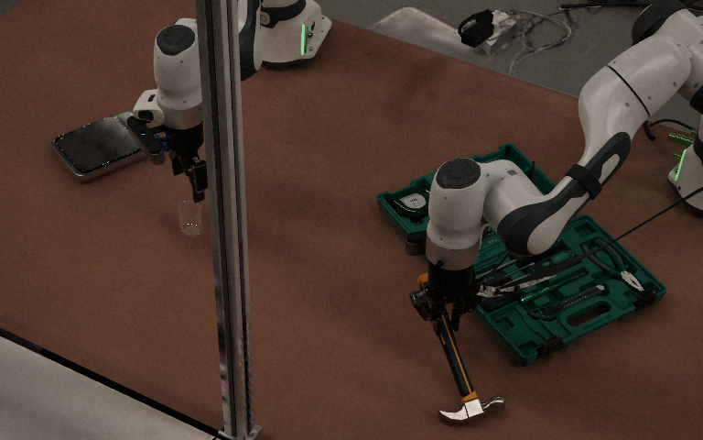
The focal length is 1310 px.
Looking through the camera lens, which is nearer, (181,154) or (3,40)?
(181,154)

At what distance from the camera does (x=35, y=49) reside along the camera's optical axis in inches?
121.28

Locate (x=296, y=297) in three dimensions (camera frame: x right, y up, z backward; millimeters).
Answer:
(-106, -148, -2496)

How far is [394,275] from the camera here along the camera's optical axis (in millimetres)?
2542

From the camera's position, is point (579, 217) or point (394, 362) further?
point (579, 217)

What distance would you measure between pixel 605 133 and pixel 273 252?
79.0 centimetres

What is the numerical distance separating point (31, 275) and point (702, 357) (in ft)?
4.19

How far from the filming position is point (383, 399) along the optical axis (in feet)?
7.60

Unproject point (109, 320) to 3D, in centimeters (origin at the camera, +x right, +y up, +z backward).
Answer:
(-45.3, -18.8, -244.9)

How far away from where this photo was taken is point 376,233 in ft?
8.62

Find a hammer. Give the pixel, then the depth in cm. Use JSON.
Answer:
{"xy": [469, 405], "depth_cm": 226.7}

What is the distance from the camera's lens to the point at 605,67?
6.926 feet

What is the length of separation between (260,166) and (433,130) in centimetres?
39.4

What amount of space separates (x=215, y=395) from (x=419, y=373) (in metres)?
0.37

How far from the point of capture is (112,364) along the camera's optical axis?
2.37 metres

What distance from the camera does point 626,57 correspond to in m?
2.09

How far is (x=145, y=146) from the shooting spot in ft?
7.83

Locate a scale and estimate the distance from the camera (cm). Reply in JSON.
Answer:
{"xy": [84, 156], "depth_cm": 275.6}

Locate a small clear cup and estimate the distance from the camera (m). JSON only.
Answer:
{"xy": [190, 226], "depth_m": 2.591}
